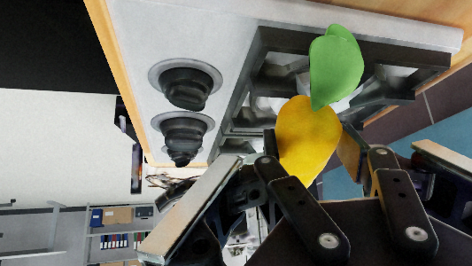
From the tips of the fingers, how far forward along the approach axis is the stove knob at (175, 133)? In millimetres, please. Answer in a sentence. Only counting the approach direction, the stove knob at (175, 133) is forward of the fingertip plane by 66 millimeters.
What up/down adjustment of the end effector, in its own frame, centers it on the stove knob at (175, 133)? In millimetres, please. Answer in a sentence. The up/down offset of the stove knob at (175, 133) from the tool axis, in gripper coordinates, is 25 millimeters down.
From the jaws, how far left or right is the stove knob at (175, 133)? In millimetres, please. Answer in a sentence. The horizontal offset in the image from the tool tip to the stove knob at (175, 133) is 102 millimeters left.
